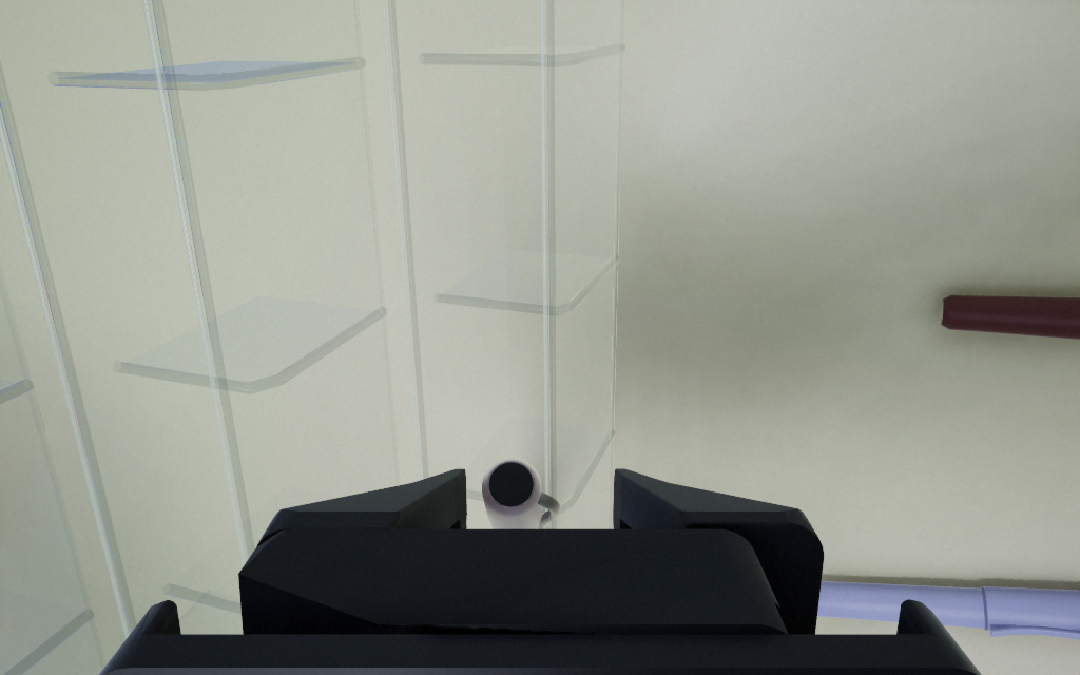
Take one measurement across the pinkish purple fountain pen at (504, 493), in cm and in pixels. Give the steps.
Actual size ~ 1.4 cm
Opposite edges: (482, 493), (546, 493)
Apparent size = 546 - 482 = 64 px
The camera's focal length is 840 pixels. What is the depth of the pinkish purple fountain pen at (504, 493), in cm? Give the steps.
Distance = focal length * actual size / apparent size = 840 * 1.4 / 64 = 18.4 cm
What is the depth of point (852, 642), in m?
0.096
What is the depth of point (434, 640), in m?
0.097
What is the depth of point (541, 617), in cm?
10.3
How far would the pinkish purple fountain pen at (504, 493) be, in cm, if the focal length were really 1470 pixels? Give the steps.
Distance = focal length * actual size / apparent size = 1470 * 1.4 / 64 = 32.2 cm
